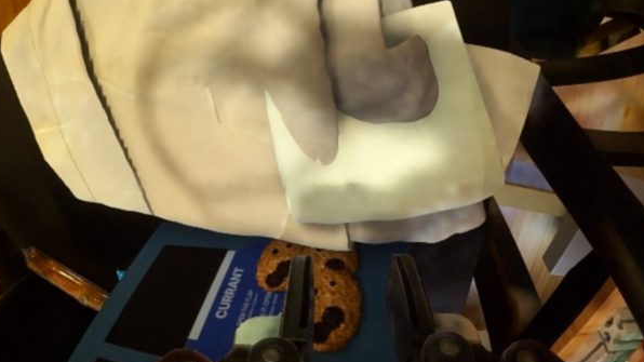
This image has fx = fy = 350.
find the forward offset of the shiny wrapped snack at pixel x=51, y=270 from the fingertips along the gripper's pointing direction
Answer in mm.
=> 149
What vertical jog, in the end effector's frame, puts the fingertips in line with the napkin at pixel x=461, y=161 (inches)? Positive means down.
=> -0.7
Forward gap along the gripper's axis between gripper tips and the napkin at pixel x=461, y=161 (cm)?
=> 6.4
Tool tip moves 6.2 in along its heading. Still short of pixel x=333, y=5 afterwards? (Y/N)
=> N
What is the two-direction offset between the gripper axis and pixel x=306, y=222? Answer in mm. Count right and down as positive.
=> [-21, +29]
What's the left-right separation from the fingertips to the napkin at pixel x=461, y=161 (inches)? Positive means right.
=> +2.3
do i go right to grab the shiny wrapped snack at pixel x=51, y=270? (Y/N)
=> N
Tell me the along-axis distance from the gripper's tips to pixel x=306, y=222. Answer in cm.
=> 8.7
